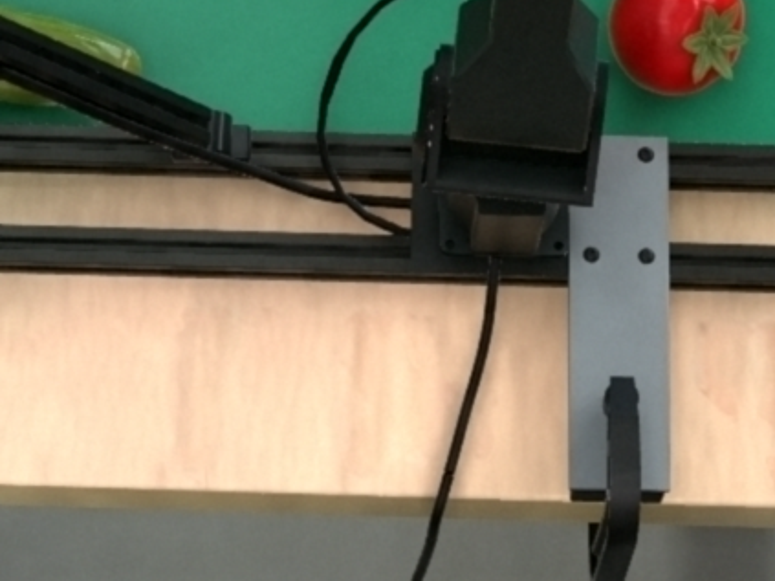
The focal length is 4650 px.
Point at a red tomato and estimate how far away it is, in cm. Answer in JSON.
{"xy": [669, 35], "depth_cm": 235.3}
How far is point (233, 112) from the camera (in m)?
2.389
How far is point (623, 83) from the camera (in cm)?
241.3
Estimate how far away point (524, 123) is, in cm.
224.8
